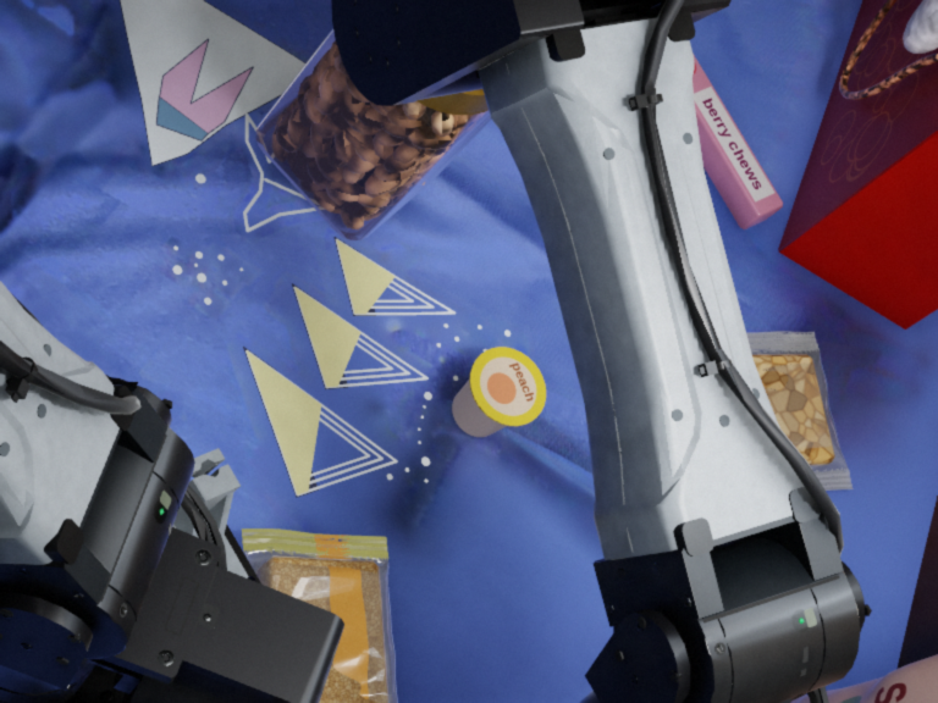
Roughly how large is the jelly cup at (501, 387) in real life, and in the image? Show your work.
Physical span ≈ 4.6 cm
Endpoints: (453, 403), (542, 375)
Span in the image = √((542 − 453)² + (403 − 375)²) = 93 px
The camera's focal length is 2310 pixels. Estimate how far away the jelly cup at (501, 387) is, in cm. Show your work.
Depth = focal length × physical span ÷ span in the image = 2310 × 4.6 ÷ 93 = 114.3 cm
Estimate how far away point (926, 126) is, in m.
1.137
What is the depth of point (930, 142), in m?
1.128
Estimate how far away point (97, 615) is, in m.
0.705
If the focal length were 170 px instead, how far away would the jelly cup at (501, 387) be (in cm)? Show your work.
Depth = focal length × physical span ÷ span in the image = 170 × 4.6 ÷ 93 = 8.4 cm
